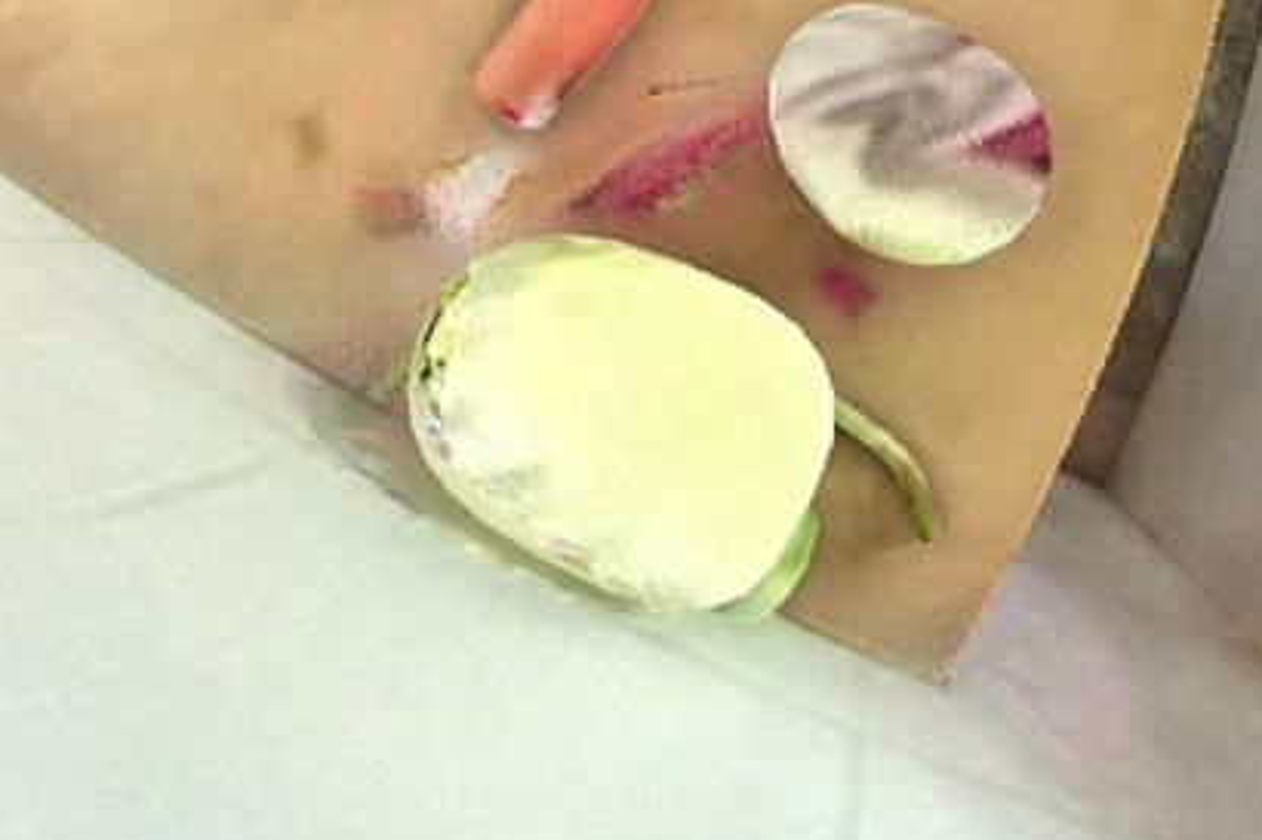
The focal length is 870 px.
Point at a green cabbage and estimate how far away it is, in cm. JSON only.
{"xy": [660, 466], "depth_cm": 21.8}
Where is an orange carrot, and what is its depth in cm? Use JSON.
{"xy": [570, 4], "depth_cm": 27.4}
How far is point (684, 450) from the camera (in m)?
0.22
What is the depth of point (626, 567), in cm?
22.7
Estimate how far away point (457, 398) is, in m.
0.24
